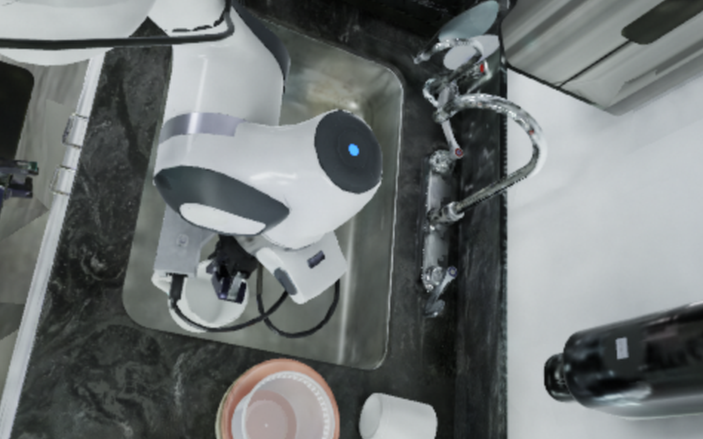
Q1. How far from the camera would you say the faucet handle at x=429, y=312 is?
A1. 99.0 centimeters

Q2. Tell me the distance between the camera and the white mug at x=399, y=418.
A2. 94.3 centimeters

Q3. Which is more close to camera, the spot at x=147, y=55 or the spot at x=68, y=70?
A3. the spot at x=147, y=55

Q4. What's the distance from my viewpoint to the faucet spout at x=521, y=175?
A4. 97.3 centimeters

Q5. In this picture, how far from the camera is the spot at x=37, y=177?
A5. 173.1 centimeters

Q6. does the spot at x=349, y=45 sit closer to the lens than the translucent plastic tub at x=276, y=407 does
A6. nope

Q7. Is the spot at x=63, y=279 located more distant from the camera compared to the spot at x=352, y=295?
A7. nope

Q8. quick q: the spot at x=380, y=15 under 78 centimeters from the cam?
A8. nope

